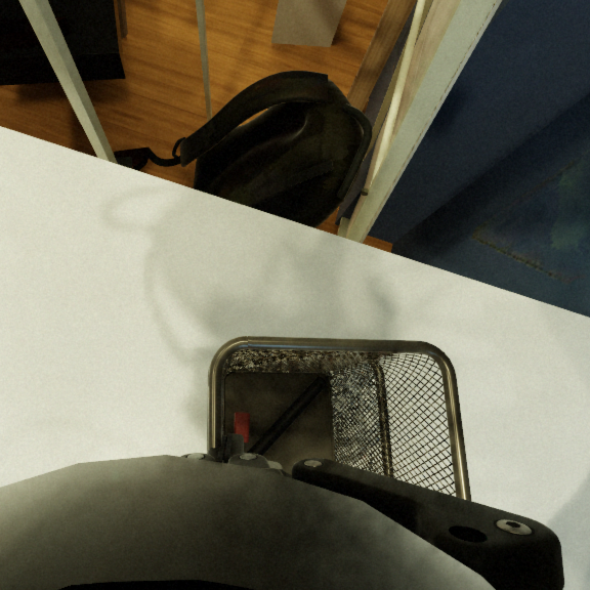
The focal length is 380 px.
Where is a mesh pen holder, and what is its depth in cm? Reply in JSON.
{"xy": [270, 386], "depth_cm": 24.7}
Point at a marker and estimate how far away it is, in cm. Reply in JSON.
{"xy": [307, 397], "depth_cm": 23.9}
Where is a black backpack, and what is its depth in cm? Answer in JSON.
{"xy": [282, 143], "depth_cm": 75.6}
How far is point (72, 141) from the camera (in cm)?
112.6
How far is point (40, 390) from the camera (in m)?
0.29
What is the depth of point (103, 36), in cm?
100.5
